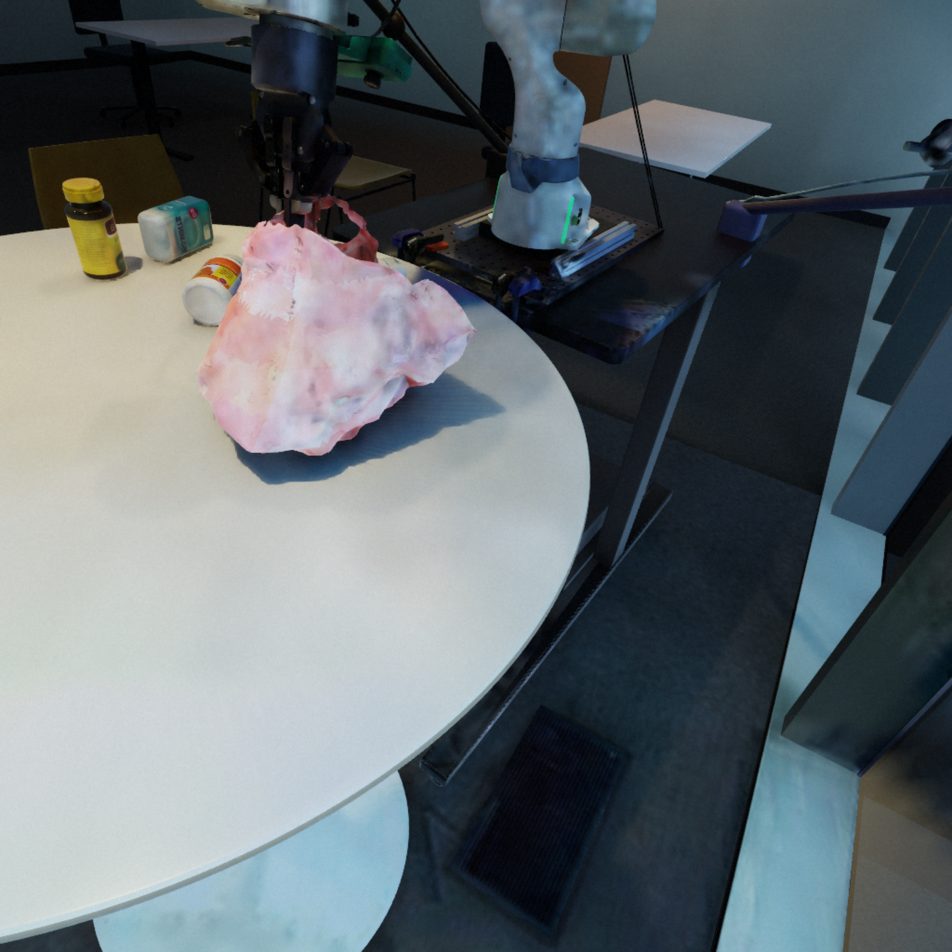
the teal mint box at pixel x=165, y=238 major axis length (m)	0.10
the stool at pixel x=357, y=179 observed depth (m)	2.37
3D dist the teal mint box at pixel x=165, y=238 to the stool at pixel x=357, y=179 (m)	1.71
